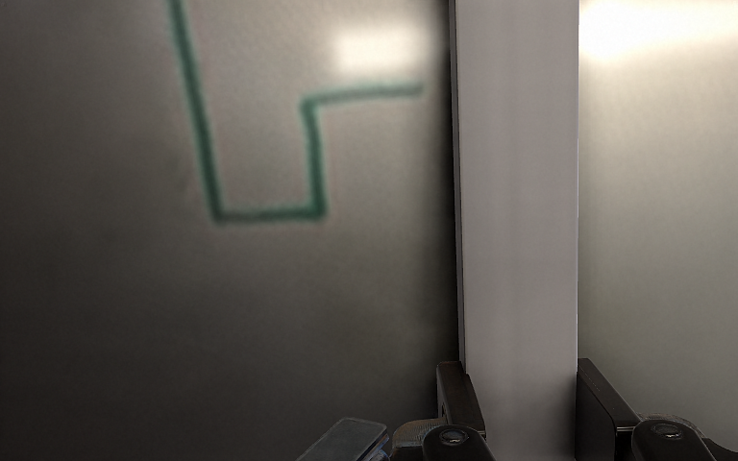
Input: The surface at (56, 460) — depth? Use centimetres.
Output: ~18.0 centimetres
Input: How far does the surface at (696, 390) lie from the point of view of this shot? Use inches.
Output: ~6.6 inches
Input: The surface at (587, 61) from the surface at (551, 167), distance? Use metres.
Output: ~0.031 metres
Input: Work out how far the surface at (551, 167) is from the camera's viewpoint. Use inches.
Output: ~5.6 inches
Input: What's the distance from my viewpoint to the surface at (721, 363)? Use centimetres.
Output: ~16.5 centimetres
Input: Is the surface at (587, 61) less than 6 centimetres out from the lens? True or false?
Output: false
